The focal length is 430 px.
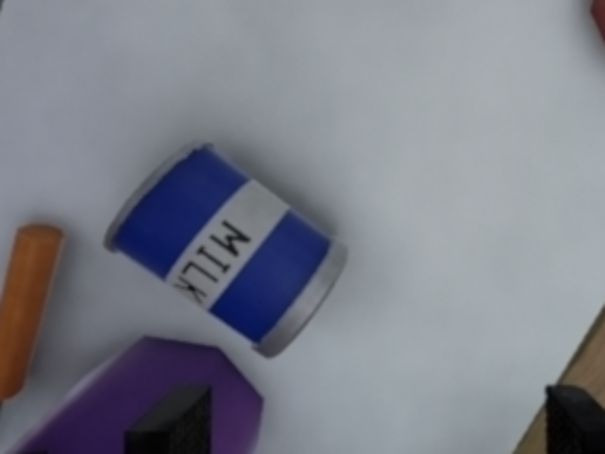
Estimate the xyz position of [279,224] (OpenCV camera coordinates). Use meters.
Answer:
(-0.005, -0.002, 0.163)

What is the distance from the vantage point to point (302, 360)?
224mm

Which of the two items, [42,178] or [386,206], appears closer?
[386,206]

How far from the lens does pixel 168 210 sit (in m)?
0.155

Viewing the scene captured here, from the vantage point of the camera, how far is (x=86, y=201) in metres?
0.218

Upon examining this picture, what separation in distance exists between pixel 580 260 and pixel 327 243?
12.0 centimetres

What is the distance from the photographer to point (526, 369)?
0.204 m

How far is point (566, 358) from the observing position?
0.198m

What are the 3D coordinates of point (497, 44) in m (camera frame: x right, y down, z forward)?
(0.083, -0.077, 0.161)

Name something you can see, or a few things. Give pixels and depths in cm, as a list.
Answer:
- milk can [220,220]: 15.6 cm

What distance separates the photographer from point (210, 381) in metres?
0.211

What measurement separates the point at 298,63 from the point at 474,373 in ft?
0.557

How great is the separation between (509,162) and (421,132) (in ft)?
0.137

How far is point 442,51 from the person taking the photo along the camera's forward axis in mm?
166

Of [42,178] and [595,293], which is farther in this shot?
[42,178]

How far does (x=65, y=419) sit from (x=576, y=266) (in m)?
0.215

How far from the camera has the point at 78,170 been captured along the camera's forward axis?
21.4cm

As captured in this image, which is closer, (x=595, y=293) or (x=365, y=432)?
(x=595, y=293)
